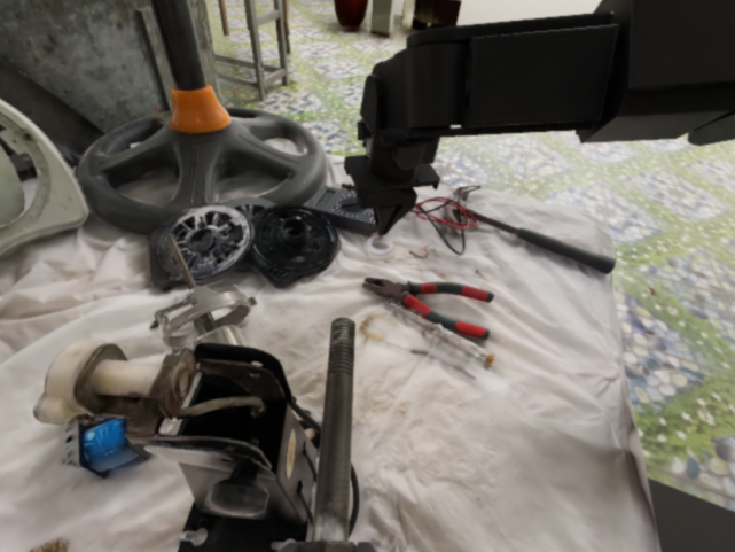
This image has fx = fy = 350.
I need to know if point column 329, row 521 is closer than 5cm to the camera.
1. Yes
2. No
2
